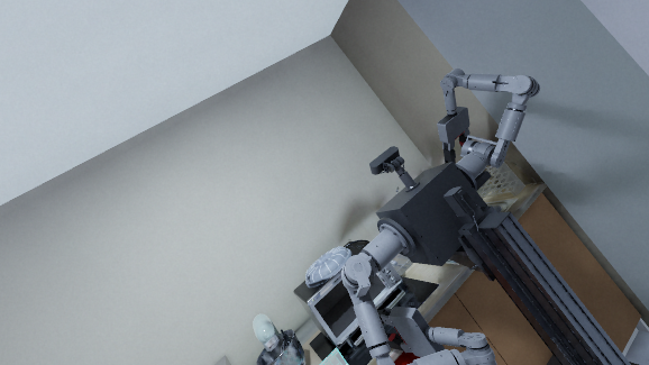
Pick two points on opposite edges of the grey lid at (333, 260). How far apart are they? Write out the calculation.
True size ~ 29.1 cm
Edge pixels: (305, 282), (349, 249)
Apparent size = sqrt((349 - 305)**2 + (282 - 249)**2) = 55 px
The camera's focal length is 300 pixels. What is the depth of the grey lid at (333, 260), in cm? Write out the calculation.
Distance from the camera = focal length * true size / apparent size = 300 * 29.1 / 55 = 158.7 cm
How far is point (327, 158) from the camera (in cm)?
207.3
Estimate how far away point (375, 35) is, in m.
2.01
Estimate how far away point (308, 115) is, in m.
2.14
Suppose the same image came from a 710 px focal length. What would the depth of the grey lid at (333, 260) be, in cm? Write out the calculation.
Distance from the camera = focal length * true size / apparent size = 710 * 29.1 / 55 = 375.7 cm
